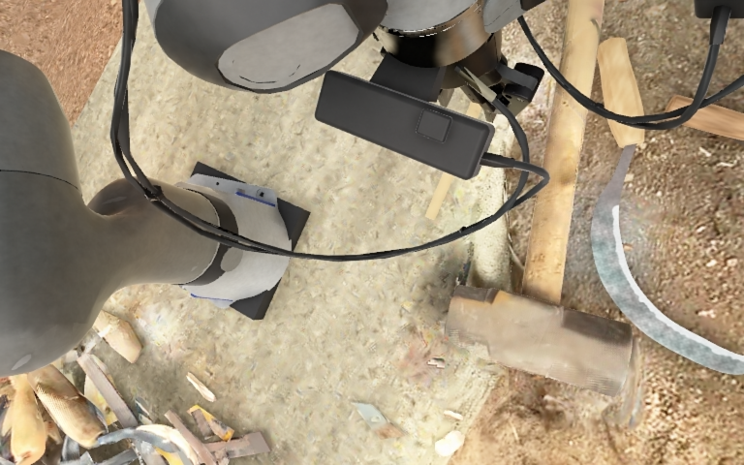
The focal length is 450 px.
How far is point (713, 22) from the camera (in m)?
0.264
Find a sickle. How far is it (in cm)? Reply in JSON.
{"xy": [616, 265], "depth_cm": 50.0}
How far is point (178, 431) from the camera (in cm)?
64.5
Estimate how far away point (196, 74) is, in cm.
22.8
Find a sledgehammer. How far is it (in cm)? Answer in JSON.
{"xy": [570, 339], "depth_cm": 45.3}
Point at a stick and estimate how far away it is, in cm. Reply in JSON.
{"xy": [440, 191], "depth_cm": 57.8}
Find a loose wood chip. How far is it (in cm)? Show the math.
Location: (121, 339)
Edge pixels: (110, 345), (129, 321)
Span in the image = √((129 - 110)² + (345 - 321)²) = 31 px
Actual span ≈ 5.0 cm
Depth = focal length × actual span / span in the image = 450 × 5.0 / 31 = 72.6 cm
